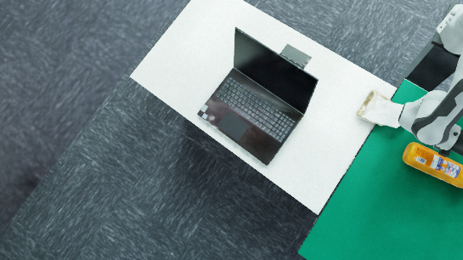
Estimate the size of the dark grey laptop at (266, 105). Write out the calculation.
Physical size: about 37.0 cm
Endpoints: (224, 79), (297, 125)
Size in the image = sqrt((297 - 224)^2 + (125 - 79)^2) = 86 px
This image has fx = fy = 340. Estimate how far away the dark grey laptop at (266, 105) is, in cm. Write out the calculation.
Depth = focal length * physical size / size in the image = 340 * 37.0 / 86 = 146.3 cm
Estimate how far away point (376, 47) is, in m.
2.24
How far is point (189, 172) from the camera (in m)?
2.13
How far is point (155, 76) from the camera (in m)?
1.51
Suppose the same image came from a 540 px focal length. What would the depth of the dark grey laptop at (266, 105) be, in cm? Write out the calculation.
Depth = focal length * physical size / size in the image = 540 * 37.0 / 86 = 232.3 cm
